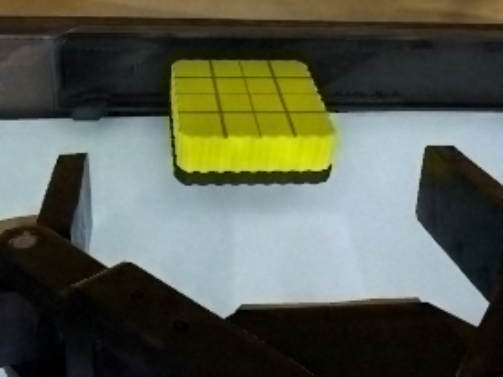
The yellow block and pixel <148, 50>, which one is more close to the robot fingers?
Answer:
The yellow block.
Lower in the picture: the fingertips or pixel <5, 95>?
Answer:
The fingertips.
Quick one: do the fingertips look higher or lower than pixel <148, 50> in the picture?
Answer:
Lower.
